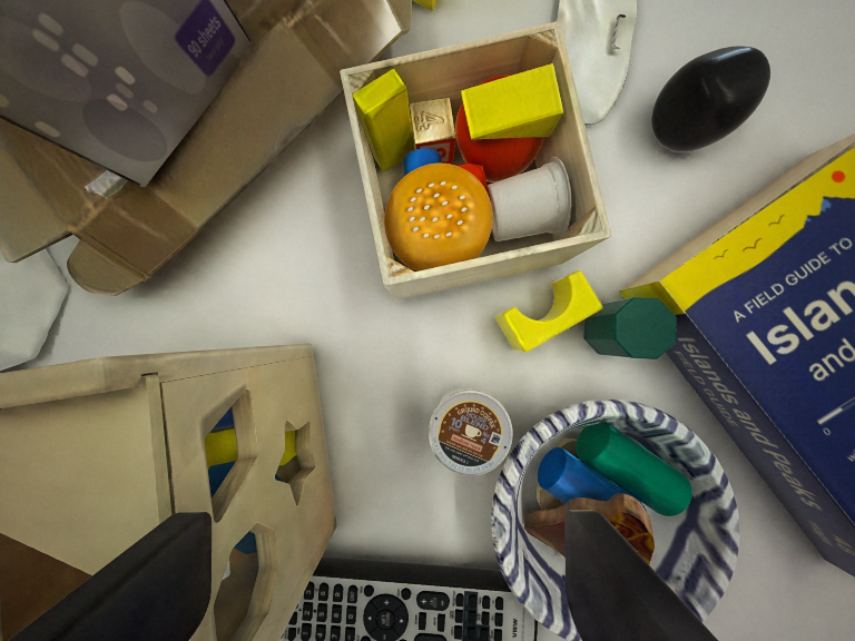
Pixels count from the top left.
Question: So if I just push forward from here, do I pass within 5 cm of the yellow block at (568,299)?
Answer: no

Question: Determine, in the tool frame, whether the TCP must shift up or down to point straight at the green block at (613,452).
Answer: down

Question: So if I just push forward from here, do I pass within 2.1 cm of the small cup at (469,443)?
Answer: no

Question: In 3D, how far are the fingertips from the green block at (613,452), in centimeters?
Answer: 16.7 cm

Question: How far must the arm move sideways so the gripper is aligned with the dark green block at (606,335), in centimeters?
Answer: 12.5 cm to the right

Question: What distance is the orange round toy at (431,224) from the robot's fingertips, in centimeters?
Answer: 15.4 cm

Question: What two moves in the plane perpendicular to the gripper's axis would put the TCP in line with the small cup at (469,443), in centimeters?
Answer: 3.2 cm to the right, then 2.4 cm down

